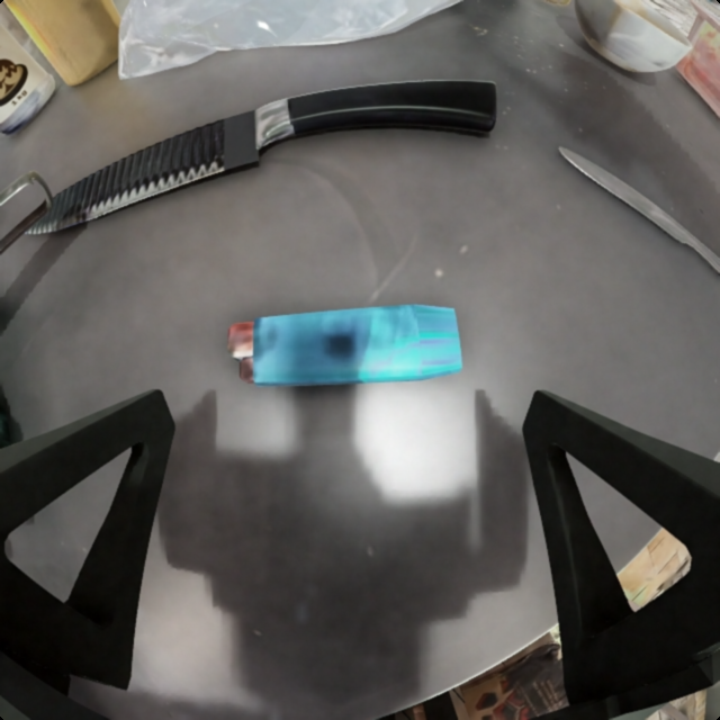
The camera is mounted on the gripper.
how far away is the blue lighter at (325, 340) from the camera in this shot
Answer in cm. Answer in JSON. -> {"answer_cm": 12.0}
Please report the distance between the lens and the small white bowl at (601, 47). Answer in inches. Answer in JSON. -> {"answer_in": 6.6}
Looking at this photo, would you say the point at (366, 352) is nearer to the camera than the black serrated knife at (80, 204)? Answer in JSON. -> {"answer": true}
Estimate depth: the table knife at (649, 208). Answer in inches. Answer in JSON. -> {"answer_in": 5.7}
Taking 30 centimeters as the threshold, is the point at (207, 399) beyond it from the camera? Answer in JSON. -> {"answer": false}
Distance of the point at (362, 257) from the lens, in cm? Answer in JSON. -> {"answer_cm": 13.9}
